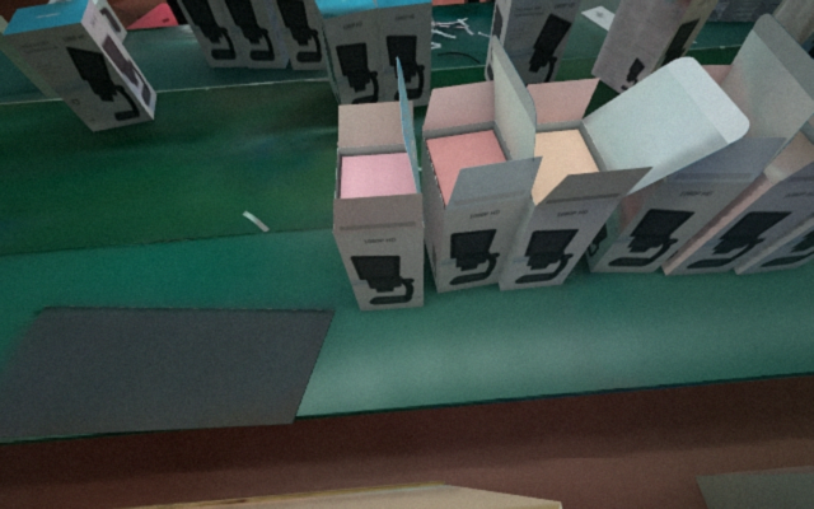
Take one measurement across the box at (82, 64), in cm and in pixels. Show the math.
True span ≈ 18.3 cm
Endpoints: (55, 91), (115, 35)
Apparent span = sqrt((115 - 55)^2 + (91 - 35)^2) = 82 px
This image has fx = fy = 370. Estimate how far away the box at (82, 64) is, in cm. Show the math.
Depth = focal length * true span / apparent span = 370 * 18.3 / 82 = 82.6 cm
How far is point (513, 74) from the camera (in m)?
0.389
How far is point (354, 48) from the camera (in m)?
0.780
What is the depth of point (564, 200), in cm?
44.1
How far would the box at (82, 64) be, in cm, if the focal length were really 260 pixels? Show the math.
Depth = focal length * true span / apparent span = 260 * 18.3 / 82 = 58.0 cm
